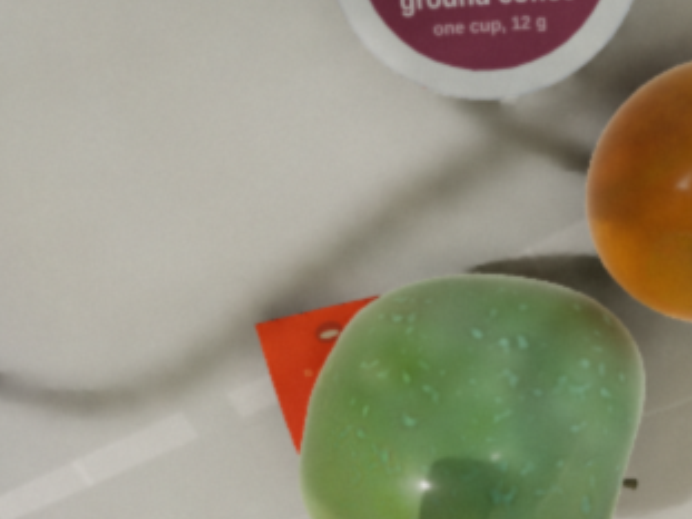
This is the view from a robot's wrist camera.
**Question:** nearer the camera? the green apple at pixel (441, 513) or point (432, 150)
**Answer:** the green apple at pixel (441, 513)

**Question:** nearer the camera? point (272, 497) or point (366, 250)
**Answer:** point (366, 250)

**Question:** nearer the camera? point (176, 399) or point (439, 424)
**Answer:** point (439, 424)

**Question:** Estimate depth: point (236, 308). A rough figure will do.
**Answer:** 21 cm

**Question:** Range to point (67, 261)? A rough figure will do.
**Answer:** 22 cm

